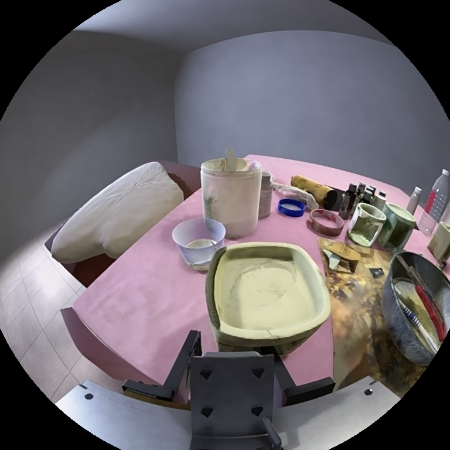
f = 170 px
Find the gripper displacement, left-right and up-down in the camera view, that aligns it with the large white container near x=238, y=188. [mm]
18 to the right, then 177 up
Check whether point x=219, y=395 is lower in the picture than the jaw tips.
yes
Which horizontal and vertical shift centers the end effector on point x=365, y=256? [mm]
274 to the right, then 58 up
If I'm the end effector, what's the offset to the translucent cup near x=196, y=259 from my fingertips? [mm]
41 to the left, then 70 up, then 95 forward
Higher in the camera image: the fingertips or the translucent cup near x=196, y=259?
the translucent cup near x=196, y=259
